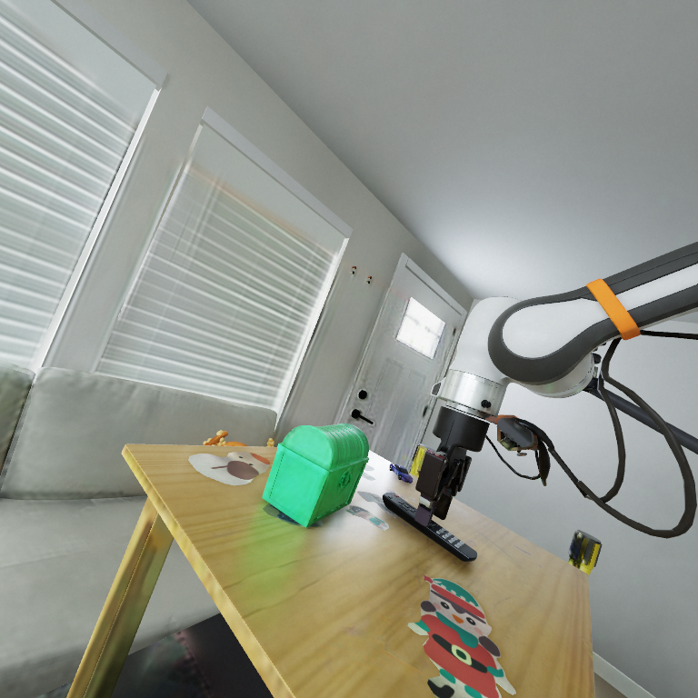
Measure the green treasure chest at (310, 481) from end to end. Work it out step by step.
Real size ~ 12.7 cm
Endpoints: (294, 519), (335, 424)
Size in pixels = sqrt((335 - 294)**2 + (519 - 424)**2) = 103 px
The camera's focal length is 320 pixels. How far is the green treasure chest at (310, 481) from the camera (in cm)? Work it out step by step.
Depth = focal length * real size / size in pixels = 320 * 12.7 / 103 = 39.5 cm
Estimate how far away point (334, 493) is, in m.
0.41
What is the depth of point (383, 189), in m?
1.90
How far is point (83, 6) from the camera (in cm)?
101.6
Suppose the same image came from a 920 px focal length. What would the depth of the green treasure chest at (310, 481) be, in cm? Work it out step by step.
Depth = focal length * real size / size in pixels = 920 * 12.7 / 103 = 113.4 cm
